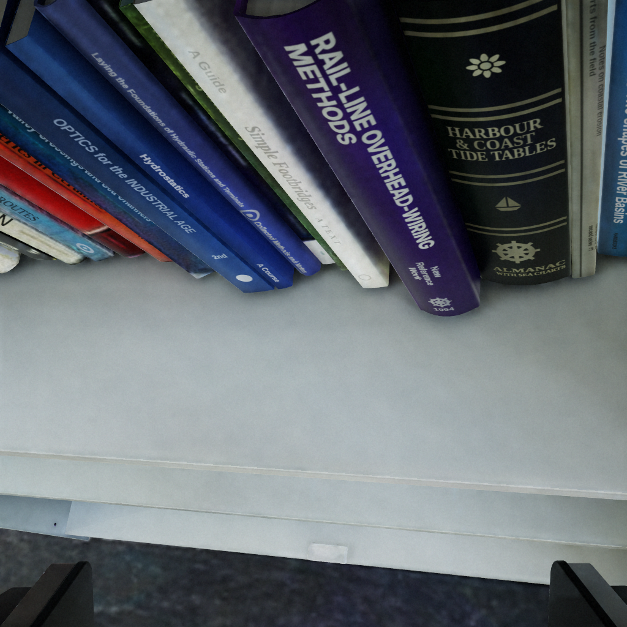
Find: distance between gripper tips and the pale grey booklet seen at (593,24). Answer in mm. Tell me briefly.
Something like 202 millimetres.
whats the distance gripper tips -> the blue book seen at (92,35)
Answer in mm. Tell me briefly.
About 221 millimetres straight-line.
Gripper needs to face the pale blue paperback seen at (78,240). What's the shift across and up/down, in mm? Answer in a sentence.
Move 161 millimetres left and 73 millimetres up.
